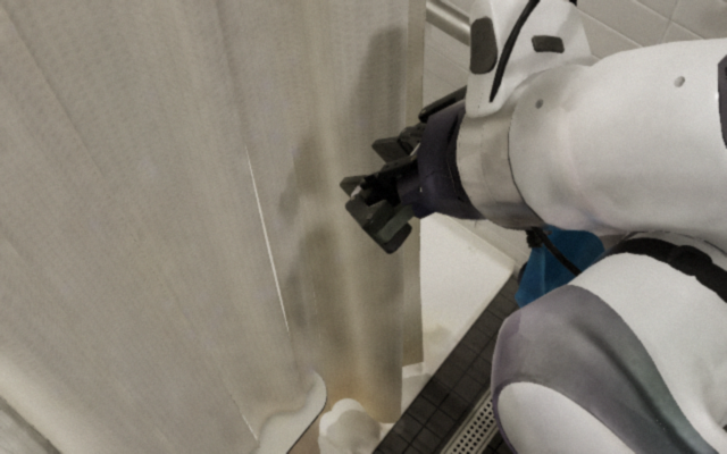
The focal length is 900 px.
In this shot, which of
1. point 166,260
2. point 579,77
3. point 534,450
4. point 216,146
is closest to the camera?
point 534,450

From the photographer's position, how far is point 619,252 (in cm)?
43.5

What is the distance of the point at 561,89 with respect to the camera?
0.44 meters

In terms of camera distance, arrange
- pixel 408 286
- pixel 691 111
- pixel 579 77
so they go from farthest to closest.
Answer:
pixel 408 286, pixel 579 77, pixel 691 111

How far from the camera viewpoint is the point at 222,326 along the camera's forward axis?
3.603ft

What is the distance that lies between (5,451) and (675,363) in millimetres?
947

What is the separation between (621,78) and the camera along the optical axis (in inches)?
15.81

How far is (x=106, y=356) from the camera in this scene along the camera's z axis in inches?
30.06

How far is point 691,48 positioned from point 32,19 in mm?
372

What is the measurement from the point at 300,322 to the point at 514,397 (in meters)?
0.83

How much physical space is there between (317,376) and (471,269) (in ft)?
2.29

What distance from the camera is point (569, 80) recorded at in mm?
446

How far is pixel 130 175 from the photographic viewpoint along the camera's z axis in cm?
72.4

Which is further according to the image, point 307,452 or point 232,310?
point 307,452

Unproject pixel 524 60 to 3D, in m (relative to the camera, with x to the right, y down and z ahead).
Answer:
(0.086, -0.089, 0.482)

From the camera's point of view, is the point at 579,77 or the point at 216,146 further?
the point at 216,146

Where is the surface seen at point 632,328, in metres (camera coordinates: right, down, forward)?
(0.114, 0.043, 0.385)

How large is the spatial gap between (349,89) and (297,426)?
84.0cm

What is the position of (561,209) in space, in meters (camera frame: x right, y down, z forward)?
(0.100, -0.009, 0.455)

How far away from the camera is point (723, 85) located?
36.2cm

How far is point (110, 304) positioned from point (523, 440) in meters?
0.45

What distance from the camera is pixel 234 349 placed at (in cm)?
118.4

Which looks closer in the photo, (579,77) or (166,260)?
(579,77)
